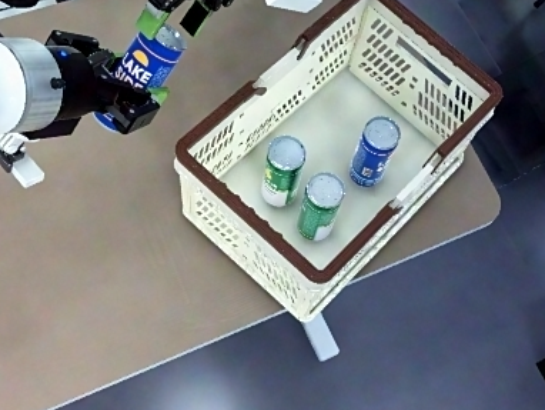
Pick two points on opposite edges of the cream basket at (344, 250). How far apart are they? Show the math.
Real span ≈ 42.7 cm
Edges: (224, 252), (435, 31)
Apparent span = √((435 - 224)² + (252 - 31)²) = 306 px
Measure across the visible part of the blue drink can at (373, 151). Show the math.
Real span ≈ 5.2 cm
Edges: (358, 144), (390, 159)
Apparent span = √((390 - 358)² + (159 - 144)²) = 35 px
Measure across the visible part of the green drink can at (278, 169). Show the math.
Real span ≈ 5.2 cm
Edges: (264, 167), (300, 174)
Apparent span = √((300 - 264)² + (174 - 167)²) = 37 px
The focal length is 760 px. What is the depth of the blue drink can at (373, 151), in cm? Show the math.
Depth = focal length · real span / apparent span = 760 · 5.2 / 35 = 112.9 cm
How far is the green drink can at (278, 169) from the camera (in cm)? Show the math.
Depth = focal length · real span / apparent span = 760 · 5.2 / 37 = 106.8 cm
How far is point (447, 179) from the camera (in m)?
1.216
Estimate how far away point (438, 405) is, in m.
1.993
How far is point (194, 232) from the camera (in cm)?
111.6
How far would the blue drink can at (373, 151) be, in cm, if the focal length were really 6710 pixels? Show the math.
Depth = focal length · real span / apparent span = 6710 · 5.2 / 35 = 996.9 cm
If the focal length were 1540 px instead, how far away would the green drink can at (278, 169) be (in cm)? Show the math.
Depth = focal length · real span / apparent span = 1540 · 5.2 / 37 = 216.4 cm
